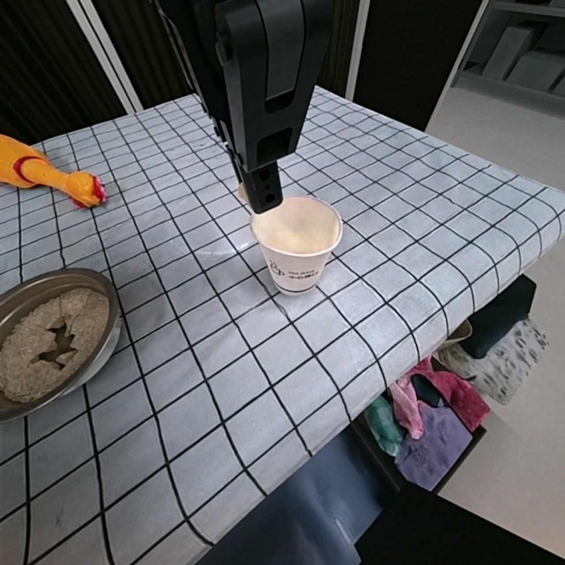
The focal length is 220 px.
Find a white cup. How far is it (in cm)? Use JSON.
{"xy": [283, 243], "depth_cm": 24.9}
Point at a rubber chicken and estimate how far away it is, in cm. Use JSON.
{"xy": [18, 156], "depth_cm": 34.1}
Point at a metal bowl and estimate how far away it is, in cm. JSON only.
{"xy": [54, 280], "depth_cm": 22.4}
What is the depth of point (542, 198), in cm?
31.0
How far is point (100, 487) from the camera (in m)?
0.168
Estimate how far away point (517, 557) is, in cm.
19.6
